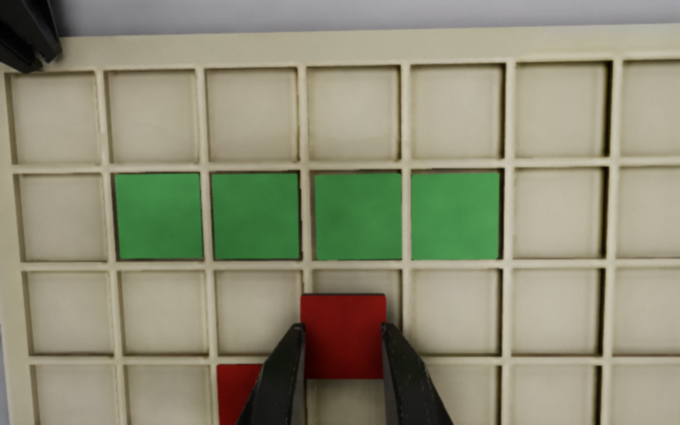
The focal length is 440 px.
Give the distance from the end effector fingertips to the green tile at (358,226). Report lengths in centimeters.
3.0 cm
